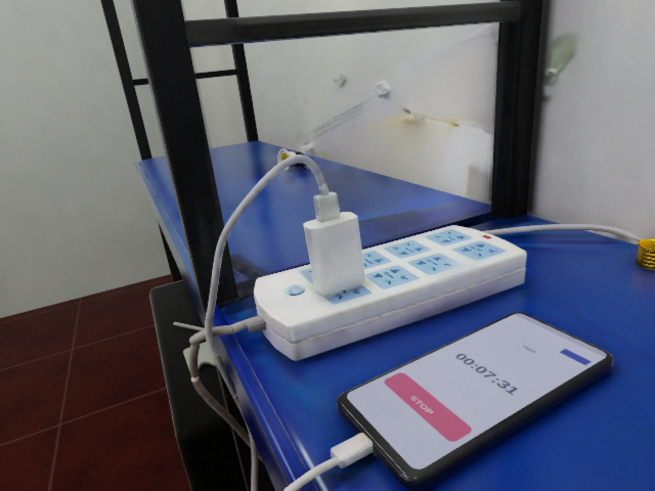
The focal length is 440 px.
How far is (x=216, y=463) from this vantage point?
518 millimetres

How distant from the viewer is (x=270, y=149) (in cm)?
130.7

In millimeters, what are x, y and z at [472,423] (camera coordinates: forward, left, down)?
(234, -77, 96)

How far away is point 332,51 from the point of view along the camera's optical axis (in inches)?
35.85

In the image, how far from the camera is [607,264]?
0.41 m

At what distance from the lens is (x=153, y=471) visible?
1.21 metres

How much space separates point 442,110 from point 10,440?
161.0cm

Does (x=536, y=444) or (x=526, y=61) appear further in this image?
(x=526, y=61)

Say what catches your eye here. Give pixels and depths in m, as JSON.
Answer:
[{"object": "gold threaded socket shell", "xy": [650, 259], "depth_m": 0.385}, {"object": "power strip cord", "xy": [226, 414], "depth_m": 0.429}, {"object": "white power strip", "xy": [316, 326], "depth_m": 0.309}, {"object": "white charger cable", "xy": [226, 233], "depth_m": 0.295}, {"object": "white phone cable", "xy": [354, 450], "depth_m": 0.225}, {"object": "white phone charger", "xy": [335, 254], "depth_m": 0.323}]

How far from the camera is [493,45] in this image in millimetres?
540

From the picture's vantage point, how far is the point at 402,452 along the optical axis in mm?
221

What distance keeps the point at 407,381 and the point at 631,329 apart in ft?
0.57

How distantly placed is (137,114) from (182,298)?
0.82 m

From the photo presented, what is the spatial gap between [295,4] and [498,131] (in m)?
0.71

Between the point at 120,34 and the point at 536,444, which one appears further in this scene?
the point at 120,34

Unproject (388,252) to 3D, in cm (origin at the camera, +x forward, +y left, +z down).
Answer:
(40.4, -5.6, 0.6)

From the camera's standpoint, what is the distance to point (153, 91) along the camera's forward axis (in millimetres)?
341

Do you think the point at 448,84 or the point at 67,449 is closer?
the point at 448,84
